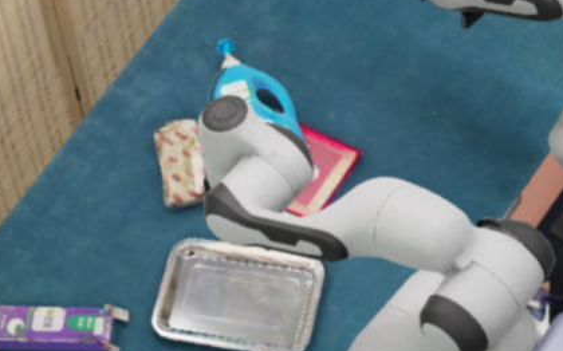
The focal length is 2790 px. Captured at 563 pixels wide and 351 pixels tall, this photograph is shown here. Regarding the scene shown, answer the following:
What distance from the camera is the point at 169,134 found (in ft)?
15.51

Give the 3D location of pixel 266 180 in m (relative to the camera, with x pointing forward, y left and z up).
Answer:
(3.988, 0.022, -0.007)

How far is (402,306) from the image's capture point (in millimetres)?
4106

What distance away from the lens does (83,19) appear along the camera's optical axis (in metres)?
5.31

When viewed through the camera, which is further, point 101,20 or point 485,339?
point 101,20

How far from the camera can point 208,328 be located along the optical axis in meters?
4.56

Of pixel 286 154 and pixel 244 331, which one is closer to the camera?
pixel 286 154

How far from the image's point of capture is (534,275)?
3.81m

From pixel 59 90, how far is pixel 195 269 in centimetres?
86.5

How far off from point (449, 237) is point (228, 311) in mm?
862

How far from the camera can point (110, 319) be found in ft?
14.90

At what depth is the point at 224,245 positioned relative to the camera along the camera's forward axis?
461.5cm

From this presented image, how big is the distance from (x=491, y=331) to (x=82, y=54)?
5.849 ft

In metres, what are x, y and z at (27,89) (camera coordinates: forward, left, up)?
(5.235, 0.477, 0.162)

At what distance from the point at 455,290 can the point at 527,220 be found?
4.884ft

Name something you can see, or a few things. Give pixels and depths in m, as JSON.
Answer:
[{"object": "purple carton", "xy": [48, 331], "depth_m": 4.540}, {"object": "silver tray", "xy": [225, 276], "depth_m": 4.604}]

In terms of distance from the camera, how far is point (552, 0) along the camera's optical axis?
13.271 feet
